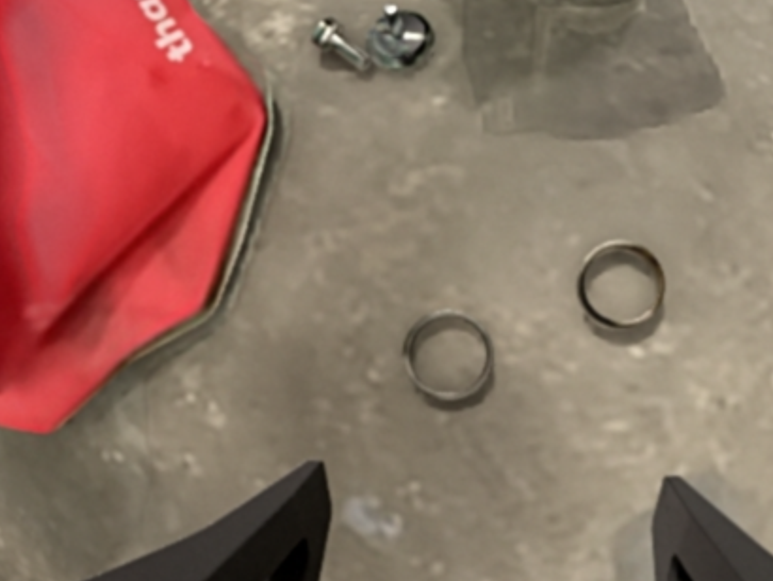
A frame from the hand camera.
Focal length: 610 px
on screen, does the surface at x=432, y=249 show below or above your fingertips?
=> above
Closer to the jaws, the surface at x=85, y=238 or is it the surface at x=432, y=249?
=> surface at x=432, y=249
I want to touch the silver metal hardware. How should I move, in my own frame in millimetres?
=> left by 43, up by 66 and forward by 199
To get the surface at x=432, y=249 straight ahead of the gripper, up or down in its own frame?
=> down
